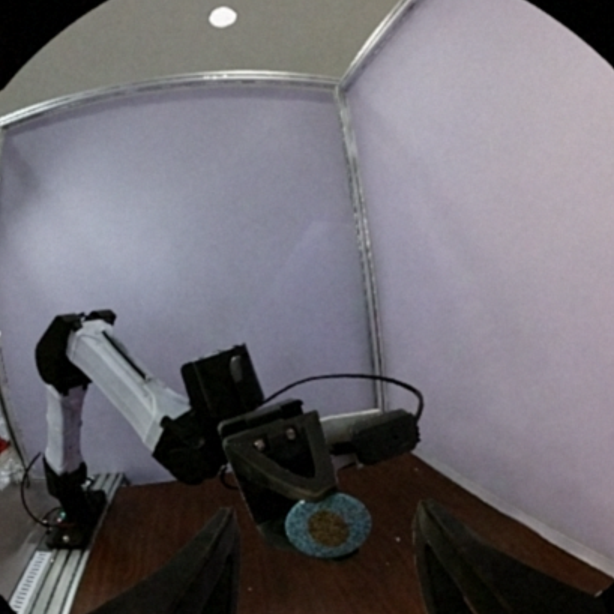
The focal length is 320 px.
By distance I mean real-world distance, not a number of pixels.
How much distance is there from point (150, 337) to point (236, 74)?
0.733m

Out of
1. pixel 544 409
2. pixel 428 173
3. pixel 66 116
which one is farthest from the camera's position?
pixel 66 116

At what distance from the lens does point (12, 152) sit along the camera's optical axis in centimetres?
54.0

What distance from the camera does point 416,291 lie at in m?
0.657

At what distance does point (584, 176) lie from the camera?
0.257 metres

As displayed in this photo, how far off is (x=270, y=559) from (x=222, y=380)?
34.2 cm

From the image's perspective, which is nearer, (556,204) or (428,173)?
(556,204)

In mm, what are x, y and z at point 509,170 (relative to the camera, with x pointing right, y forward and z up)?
(298, 372, 206)

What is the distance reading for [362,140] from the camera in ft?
2.523

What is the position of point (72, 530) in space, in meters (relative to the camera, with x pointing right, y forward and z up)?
(-0.447, 0.371, -0.412)

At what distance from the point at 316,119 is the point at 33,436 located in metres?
1.184

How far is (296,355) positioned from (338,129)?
0.650 metres

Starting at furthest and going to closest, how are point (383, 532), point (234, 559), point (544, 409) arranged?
point (383, 532) → point (544, 409) → point (234, 559)

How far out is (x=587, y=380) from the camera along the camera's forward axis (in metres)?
0.287

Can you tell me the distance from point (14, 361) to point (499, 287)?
1087 mm

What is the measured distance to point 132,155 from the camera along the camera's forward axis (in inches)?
25.97

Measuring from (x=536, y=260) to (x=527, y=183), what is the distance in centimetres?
11.0

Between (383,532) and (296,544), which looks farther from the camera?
(383,532)

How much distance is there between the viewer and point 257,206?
2.489 ft

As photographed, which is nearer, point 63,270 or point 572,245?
point 572,245

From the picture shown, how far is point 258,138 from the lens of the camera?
0.756m

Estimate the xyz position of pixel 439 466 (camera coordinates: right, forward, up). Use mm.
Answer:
(294, 601, -354)

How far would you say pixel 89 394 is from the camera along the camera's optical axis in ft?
2.082
